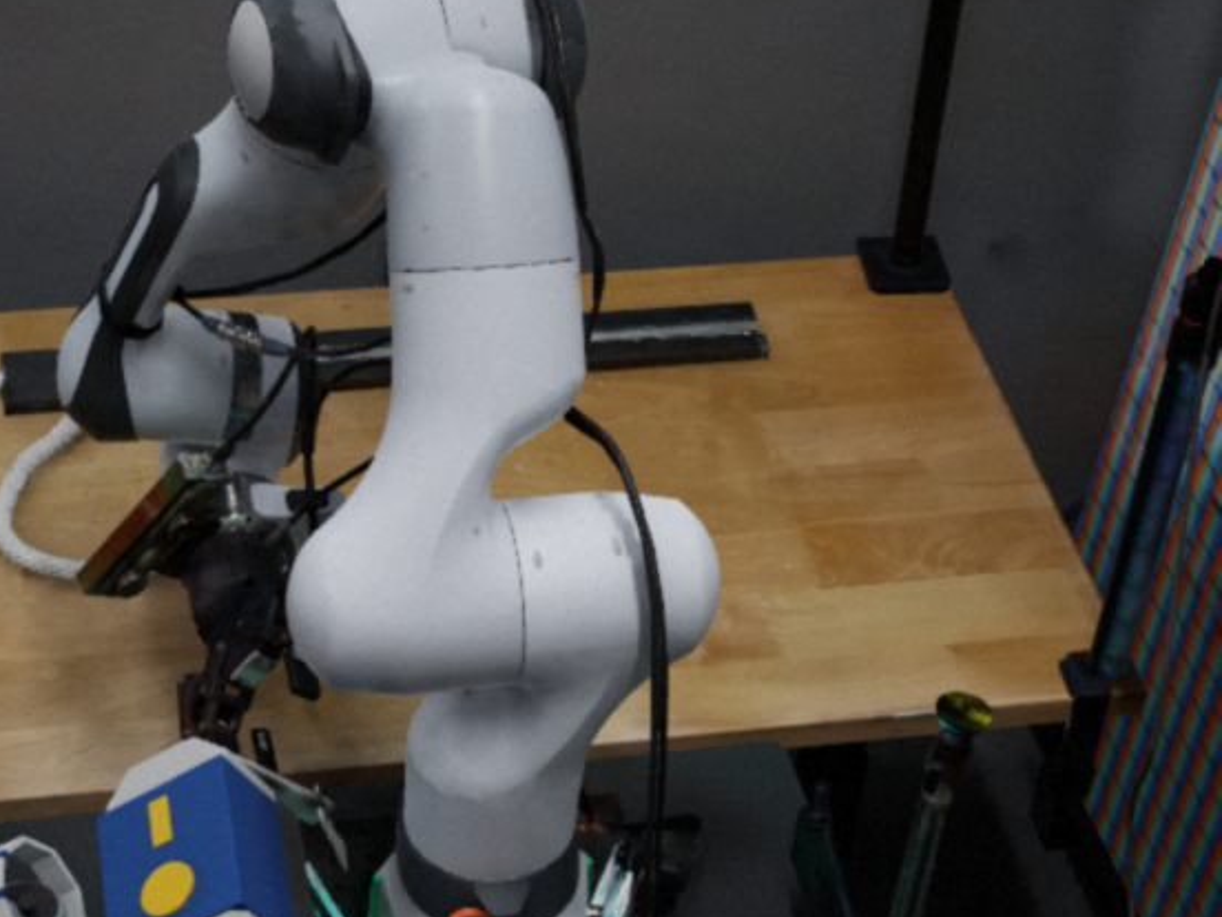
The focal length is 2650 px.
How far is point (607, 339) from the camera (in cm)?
235.7
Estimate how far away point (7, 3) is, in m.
2.353
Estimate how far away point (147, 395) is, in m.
1.845
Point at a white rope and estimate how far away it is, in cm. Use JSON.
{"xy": [16, 486], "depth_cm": 217.8}
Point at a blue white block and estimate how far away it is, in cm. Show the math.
Pixel: (218, 887)
Edges: (104, 906), (309, 887)
Size in pixels = √((309 - 104)² + (906 - 887)²) = 206 px
True size ≈ 13.3 cm
Distance = focal length · true size / size in pixels = 2650 · 13.3 / 206 = 171.1 cm
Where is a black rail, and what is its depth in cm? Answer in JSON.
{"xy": [669, 331], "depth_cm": 238.0}
